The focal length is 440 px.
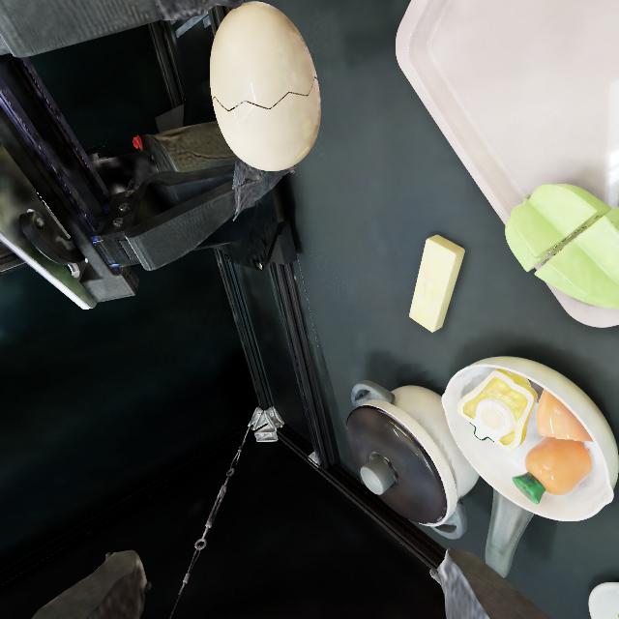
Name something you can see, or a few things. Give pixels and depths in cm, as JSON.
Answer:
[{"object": "yellow block", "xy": [432, 282], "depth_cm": 33.5}, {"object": "cookware", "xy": [374, 446], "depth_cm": 38.5}, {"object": "egg", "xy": [248, 35], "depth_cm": 14.9}]

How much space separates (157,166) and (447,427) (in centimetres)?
37.1

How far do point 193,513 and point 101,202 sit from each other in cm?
55.9

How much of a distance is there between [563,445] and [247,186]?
0.26 m

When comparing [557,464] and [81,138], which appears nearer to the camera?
[557,464]

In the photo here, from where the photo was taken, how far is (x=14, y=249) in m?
0.18

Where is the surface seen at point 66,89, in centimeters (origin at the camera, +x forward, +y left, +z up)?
(55.2, 30.4, 27.5)

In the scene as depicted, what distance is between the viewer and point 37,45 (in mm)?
137

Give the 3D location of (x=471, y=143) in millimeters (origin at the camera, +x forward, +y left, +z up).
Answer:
(269, -99, 101)

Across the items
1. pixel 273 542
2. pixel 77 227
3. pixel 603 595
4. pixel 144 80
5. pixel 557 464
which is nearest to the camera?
pixel 77 227

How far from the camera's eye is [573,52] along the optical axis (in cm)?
21.4

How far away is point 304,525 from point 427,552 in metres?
0.17

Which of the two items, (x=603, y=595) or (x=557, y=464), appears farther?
(x=603, y=595)

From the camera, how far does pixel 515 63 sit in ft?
0.78

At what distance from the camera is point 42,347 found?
0.58m

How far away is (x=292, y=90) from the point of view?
15.8 centimetres

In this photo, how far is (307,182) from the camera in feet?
1.44

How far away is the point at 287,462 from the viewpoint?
704mm
